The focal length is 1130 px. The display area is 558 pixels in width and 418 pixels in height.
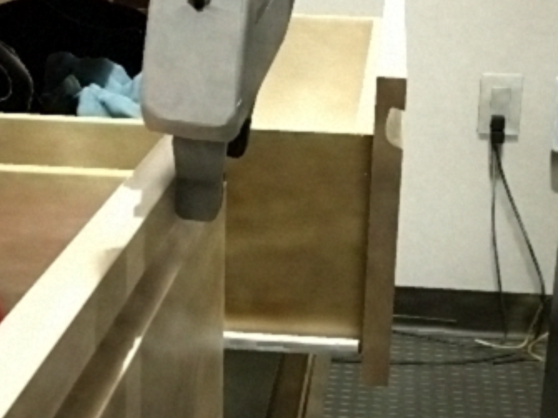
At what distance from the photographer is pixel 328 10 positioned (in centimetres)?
203.3

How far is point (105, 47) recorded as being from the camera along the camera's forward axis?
119.3 centimetres

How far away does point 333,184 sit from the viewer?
707 mm

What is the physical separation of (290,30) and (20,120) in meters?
0.594

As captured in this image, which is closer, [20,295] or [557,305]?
[20,295]

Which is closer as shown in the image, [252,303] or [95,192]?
[95,192]

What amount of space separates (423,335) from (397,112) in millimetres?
1435

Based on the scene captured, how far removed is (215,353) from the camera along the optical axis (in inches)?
24.14

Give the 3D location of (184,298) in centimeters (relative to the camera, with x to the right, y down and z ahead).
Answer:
(-4.2, 3.9, 49.7)

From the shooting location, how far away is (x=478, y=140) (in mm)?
2071

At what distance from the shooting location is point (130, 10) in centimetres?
125.4

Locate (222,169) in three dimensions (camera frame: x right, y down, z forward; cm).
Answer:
(-2.2, -1.6, 44.8)

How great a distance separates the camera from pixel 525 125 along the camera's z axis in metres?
2.054

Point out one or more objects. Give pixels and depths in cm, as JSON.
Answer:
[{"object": "outlet", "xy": [503, 89], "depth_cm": 202.8}]

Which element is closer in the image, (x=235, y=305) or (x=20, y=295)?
(x=20, y=295)

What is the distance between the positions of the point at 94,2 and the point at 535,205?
3.629 ft

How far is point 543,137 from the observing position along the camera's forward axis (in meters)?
2.057

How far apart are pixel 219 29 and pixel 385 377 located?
0.392 metres
